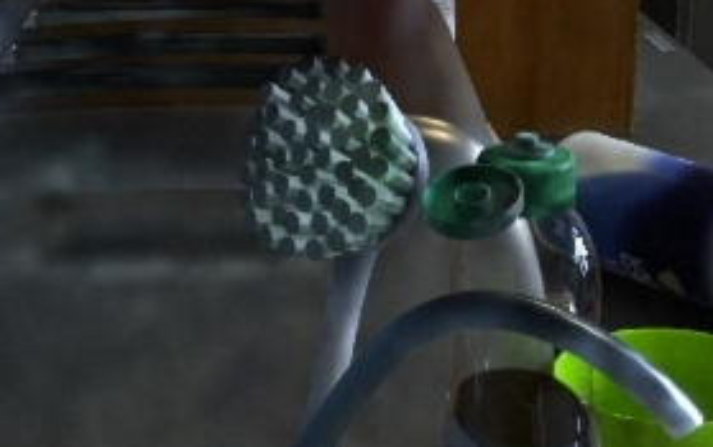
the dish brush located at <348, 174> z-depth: 20.6 inches
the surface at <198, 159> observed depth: 24.7 inches
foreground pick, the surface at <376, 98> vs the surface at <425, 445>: The surface at <376, 98>
